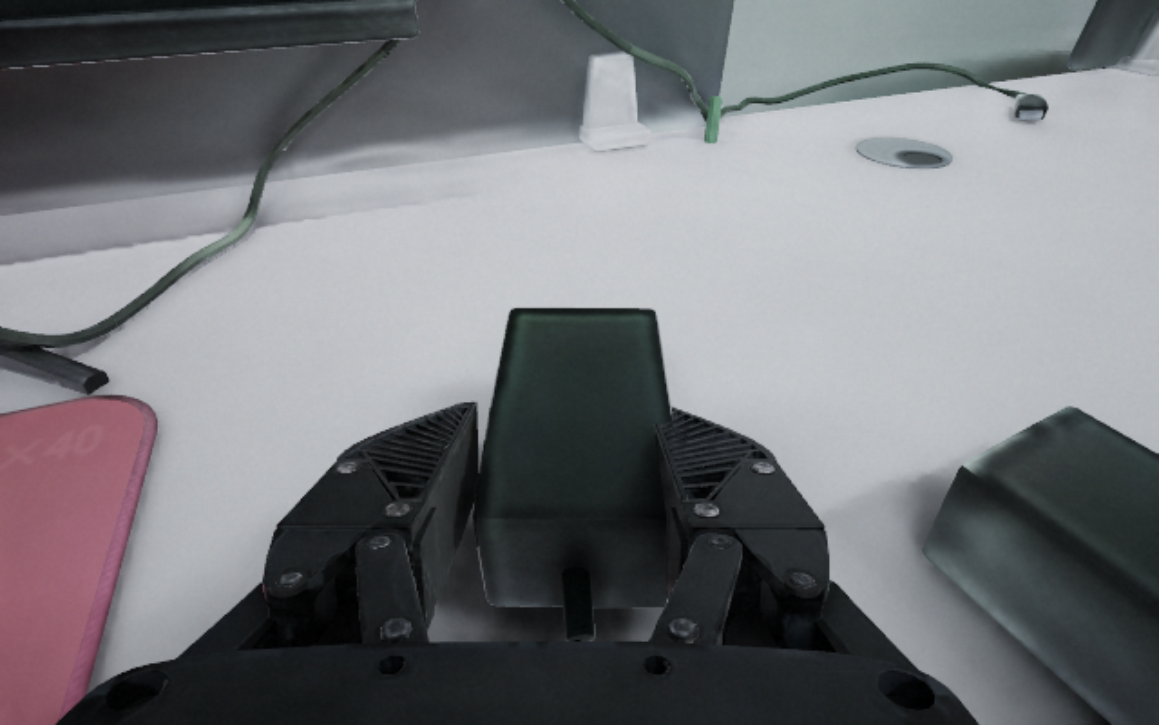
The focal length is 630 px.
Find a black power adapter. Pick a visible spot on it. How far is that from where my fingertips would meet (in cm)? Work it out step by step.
Where the fingertips would meet: at (581, 438), depth ≈ 18.4 cm
Black power adapter: at (582, 396), depth ≈ 16.9 cm
Forward = object depth - fingertip depth = 16.9 - 18.4 = -1.5 cm
Right of the fingertips ≈ 0.0 cm
Down from the fingertips ≈ -1.3 cm
Distance = √(forward² + right² + down²) = √((-1.5)² + 0.0² + (-1.3)²) = 2.0 cm
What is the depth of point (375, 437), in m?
0.151
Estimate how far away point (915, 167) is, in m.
0.424
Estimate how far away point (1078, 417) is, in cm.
17.0
